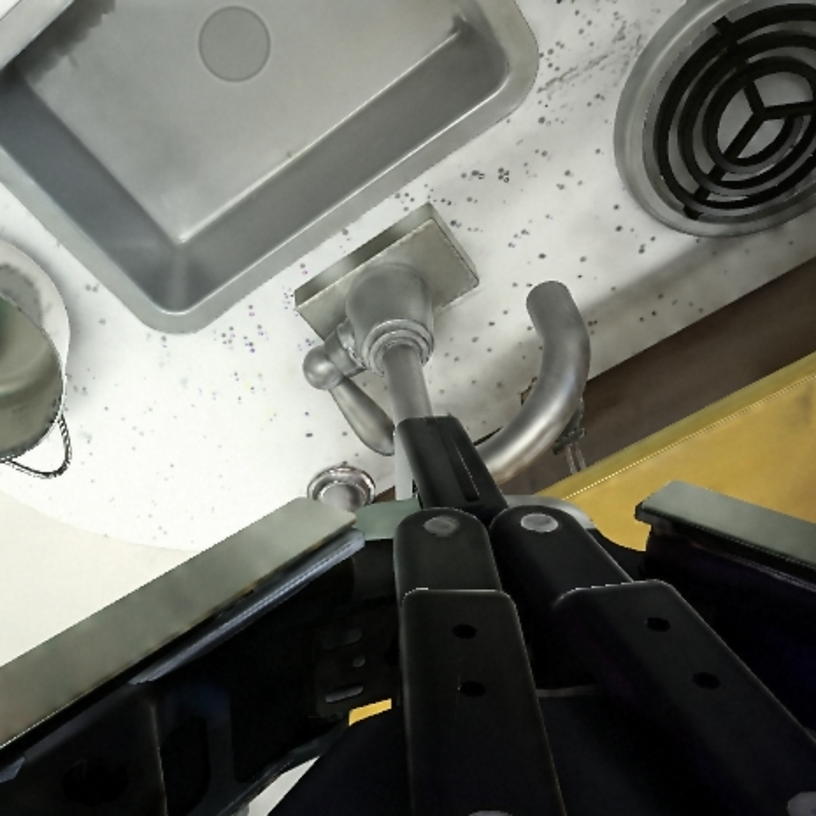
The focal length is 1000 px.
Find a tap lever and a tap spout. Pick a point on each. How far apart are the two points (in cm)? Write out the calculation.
Tap lever: at (374, 434), depth ≈ 56.1 cm
Tap spout: at (557, 311), depth ≈ 41.1 cm
Difference across the image ≈ 7.1 cm
Depth difference = 56.1 - 41.1 = 15.0 cm
Total distance = √(difference across the image² + depth difference²) = √(7.1² + 15.0²) = 16.6 cm
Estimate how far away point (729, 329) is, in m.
0.561
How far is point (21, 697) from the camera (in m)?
0.093
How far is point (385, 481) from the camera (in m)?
0.665
